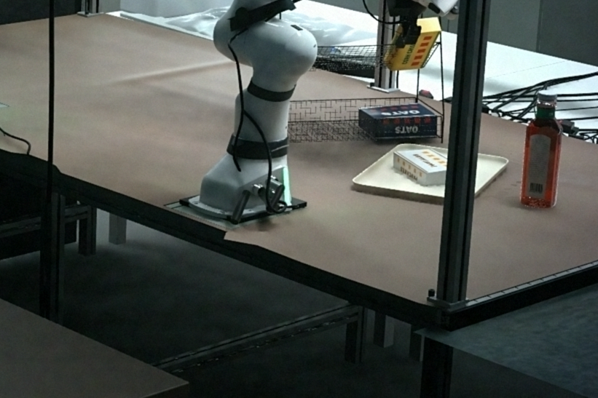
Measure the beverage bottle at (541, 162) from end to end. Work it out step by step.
True size ≈ 22.9 cm
Endpoints: (537, 207), (547, 99)
Apparent size = √((547 - 537)² + (207 - 99)²) = 108 px
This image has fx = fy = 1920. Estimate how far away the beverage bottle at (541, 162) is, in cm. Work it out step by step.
Distance = focal length · true size / apparent size = 1920 · 22.9 / 108 = 407.1 cm
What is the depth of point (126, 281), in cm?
573.2
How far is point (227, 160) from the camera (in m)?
3.926
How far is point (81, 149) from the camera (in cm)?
434.2
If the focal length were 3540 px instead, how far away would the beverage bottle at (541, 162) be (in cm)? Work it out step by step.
Distance = focal length · true size / apparent size = 3540 · 22.9 / 108 = 750.6 cm
